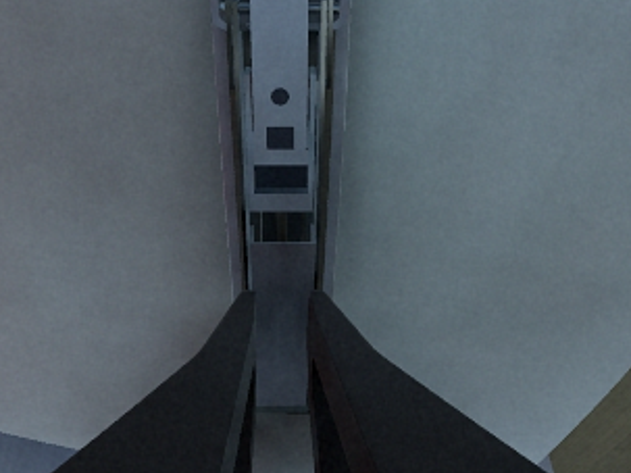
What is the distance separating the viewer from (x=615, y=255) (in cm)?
16.2

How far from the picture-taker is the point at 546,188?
0.145m

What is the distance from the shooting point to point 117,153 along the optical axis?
5.28 inches

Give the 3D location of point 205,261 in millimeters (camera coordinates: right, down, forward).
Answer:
(-29, 7, 157)

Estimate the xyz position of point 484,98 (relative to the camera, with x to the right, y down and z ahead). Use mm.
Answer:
(38, -30, 128)

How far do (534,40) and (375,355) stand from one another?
7.7 centimetres

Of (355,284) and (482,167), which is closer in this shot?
(482,167)

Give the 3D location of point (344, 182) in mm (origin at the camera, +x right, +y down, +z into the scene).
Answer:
(7, -13, 142)

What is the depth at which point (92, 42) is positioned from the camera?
0.115m

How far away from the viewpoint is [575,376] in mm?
201

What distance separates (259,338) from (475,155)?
0.066m

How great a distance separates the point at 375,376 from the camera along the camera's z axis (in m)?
0.083

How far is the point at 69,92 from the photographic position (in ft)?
0.403

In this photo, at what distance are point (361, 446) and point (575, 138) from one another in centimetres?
10.2

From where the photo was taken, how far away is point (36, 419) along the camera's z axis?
0.700 feet

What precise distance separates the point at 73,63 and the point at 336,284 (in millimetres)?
90

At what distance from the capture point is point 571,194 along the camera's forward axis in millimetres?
147

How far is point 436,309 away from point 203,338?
0.233 feet

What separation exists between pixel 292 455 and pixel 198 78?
0.532ft
